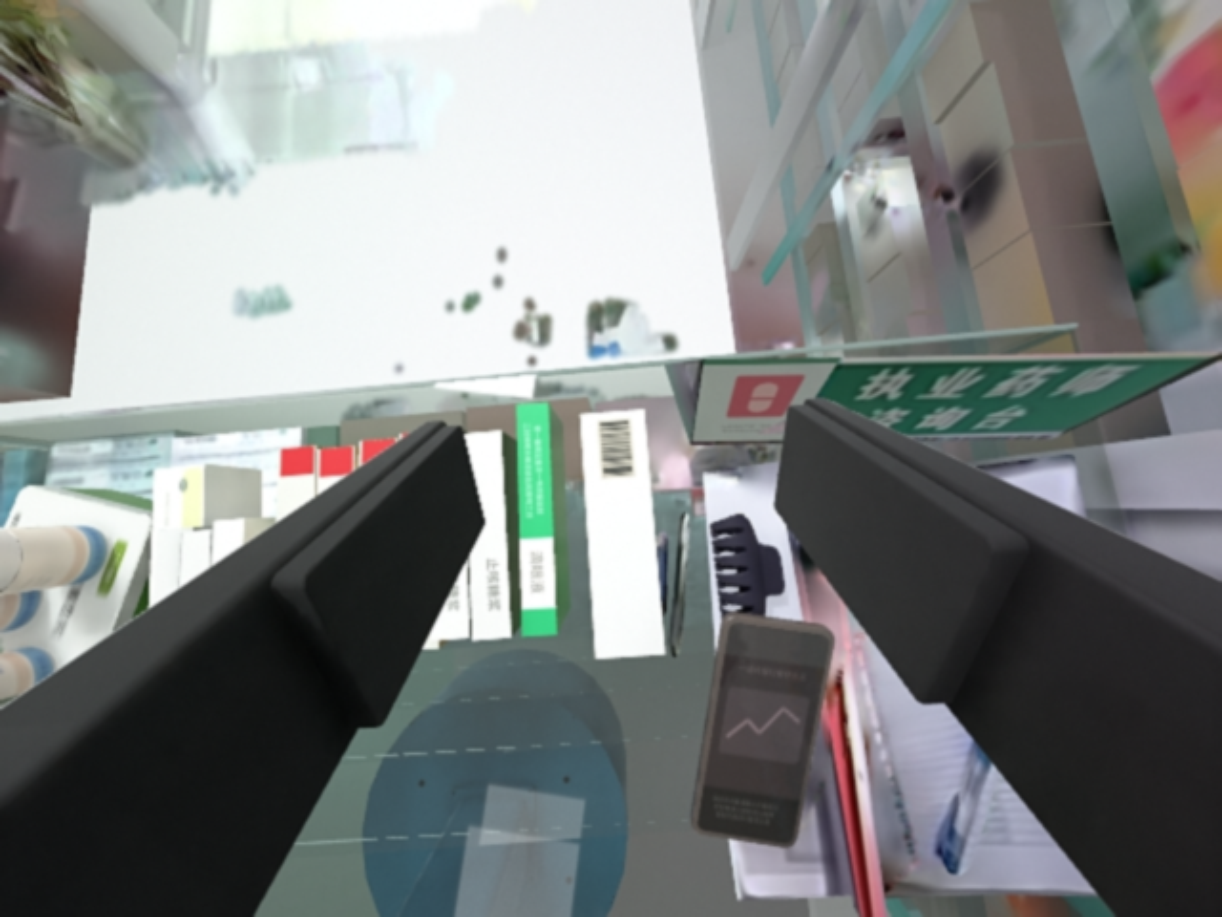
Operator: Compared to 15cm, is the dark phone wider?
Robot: No.
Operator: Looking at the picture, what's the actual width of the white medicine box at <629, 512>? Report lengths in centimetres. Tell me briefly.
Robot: It measures about 3.6cm.
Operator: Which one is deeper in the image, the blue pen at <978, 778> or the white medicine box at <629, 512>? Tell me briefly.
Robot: It's the blue pen.
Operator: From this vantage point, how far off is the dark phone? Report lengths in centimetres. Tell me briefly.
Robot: Roughly 25.2cm.
